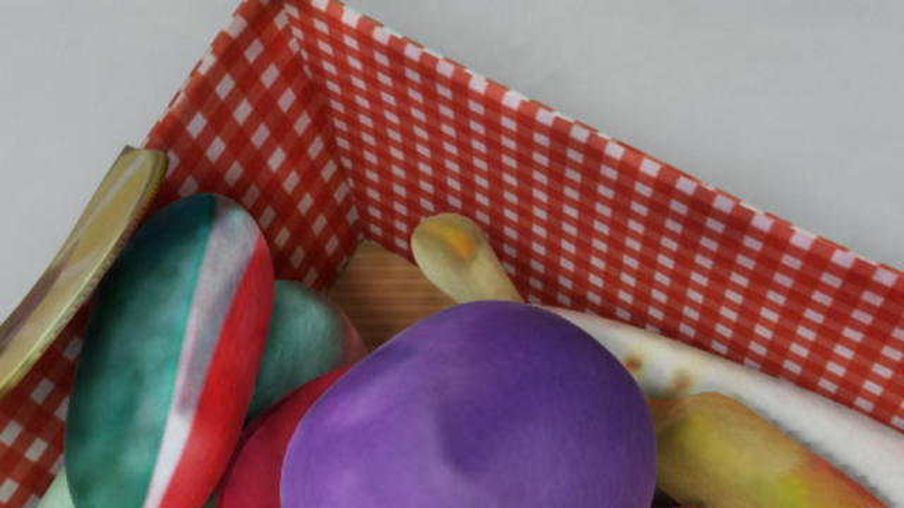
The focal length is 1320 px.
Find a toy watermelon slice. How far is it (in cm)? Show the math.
Pixel: (205, 361)
Endpoints: (85, 335), (256, 378)
Span in pixels = sqrt((256 - 85)^2 + (378 - 335)^2) = 176 px
Actual span ≈ 3.6 cm
Depth = focal length * actual span / span in pixels = 1320 * 3.6 / 176 = 27.0 cm
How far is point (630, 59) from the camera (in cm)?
38.6
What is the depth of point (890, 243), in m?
0.358
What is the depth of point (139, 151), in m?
0.272
